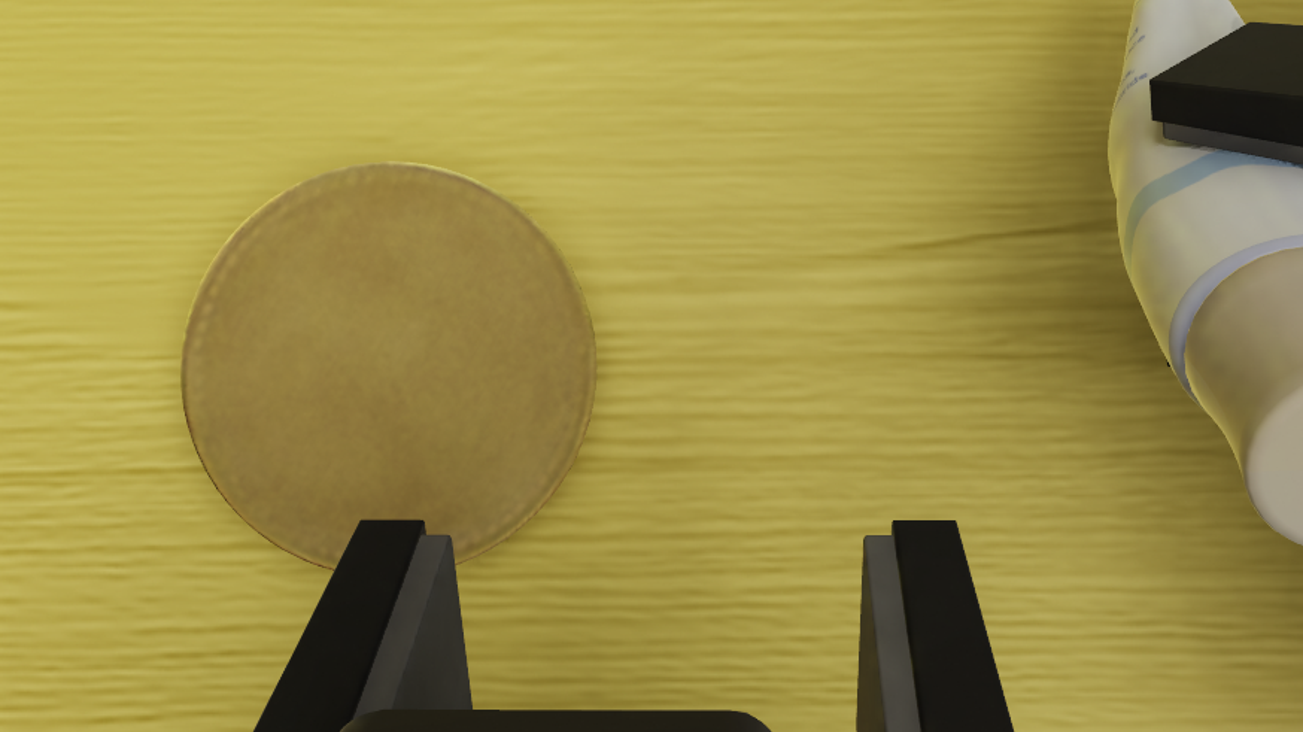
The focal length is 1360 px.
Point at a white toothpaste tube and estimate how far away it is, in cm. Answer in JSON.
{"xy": [1182, 213], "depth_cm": 19.0}
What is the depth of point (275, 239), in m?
0.328
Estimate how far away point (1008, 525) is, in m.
0.330
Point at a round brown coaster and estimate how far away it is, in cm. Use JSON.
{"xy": [385, 325], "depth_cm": 32.8}
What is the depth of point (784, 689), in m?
0.328
